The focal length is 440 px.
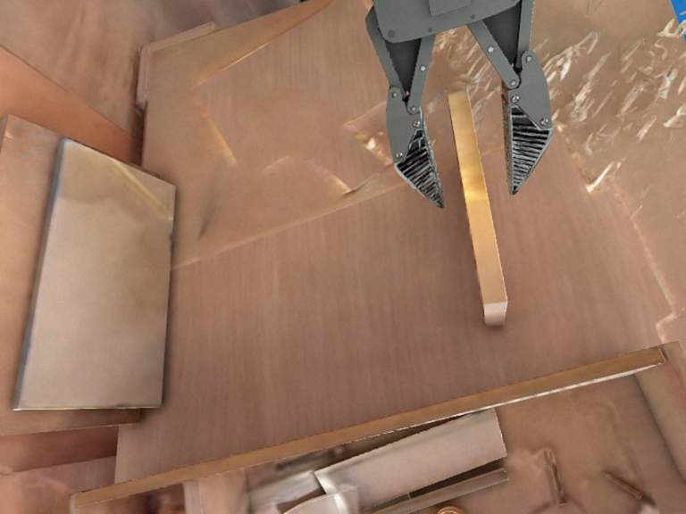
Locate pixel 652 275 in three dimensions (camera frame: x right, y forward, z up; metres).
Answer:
(0.254, 0.364, -0.015)

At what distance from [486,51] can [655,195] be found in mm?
225

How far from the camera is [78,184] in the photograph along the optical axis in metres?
0.452

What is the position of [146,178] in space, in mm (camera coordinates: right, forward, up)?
(-228, 513, 91)

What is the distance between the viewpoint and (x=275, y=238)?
48.5cm

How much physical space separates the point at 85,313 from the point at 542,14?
0.549 m

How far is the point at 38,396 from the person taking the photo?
1.260 feet

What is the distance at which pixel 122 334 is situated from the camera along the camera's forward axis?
0.451 meters

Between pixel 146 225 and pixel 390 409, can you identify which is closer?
pixel 390 409

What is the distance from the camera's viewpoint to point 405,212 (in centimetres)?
44.6

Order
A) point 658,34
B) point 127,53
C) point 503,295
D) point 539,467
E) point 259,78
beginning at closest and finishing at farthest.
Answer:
1. point 503,295
2. point 539,467
3. point 658,34
4. point 259,78
5. point 127,53

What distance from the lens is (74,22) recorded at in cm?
55.1

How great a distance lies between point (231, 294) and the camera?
0.482 m

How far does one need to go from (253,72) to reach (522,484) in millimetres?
528

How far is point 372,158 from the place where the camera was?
47.5cm

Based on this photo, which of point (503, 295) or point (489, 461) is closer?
point (503, 295)

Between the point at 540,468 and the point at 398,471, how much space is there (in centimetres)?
10.9

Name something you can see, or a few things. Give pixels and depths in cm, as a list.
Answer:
- wooden offcut (484,231): 30.4 cm
